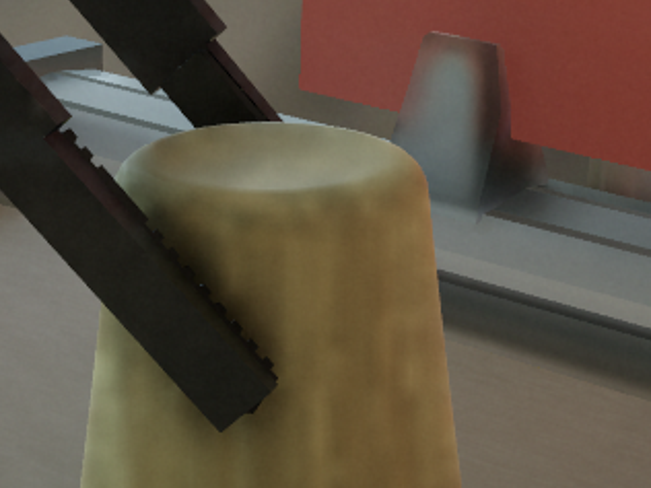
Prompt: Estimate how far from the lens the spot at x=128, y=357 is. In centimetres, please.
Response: 35.5 centimetres

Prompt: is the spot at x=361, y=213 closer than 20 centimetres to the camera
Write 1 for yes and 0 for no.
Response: 0

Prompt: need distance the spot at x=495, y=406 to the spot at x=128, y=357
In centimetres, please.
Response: 49.0 centimetres

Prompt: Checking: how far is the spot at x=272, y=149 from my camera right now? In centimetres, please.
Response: 37.0 centimetres

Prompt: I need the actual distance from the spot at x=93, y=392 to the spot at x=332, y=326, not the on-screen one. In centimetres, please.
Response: 5.2 centimetres

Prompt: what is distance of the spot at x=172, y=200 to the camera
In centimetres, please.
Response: 34.5 centimetres

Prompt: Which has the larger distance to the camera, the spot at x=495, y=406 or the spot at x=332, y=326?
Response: the spot at x=495, y=406

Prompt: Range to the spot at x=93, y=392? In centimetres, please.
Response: 37.0 centimetres

